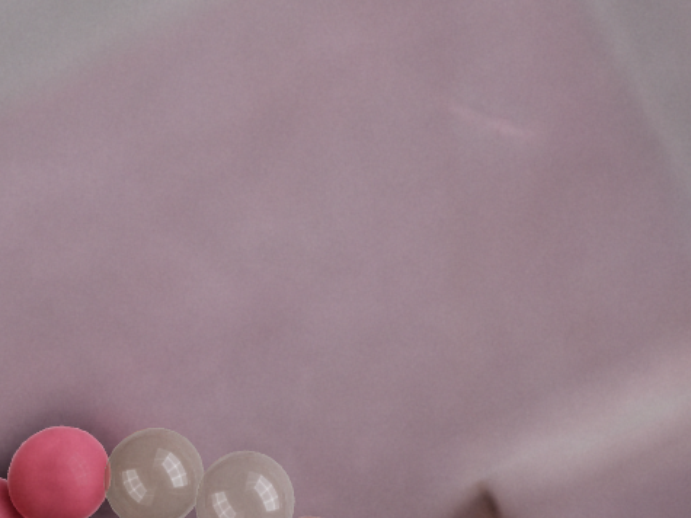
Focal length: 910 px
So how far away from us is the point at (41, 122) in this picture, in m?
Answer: Approximately 0.099 metres.
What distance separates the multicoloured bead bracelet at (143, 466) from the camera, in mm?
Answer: Approximately 91 millimetres.
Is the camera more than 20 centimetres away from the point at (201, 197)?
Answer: Nope.
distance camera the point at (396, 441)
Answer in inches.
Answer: Approximately 4.0 inches.
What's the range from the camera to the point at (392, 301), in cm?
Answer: Approximately 10.1 centimetres.
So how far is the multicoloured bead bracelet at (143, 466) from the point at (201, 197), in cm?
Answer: Approximately 2.9 centimetres.
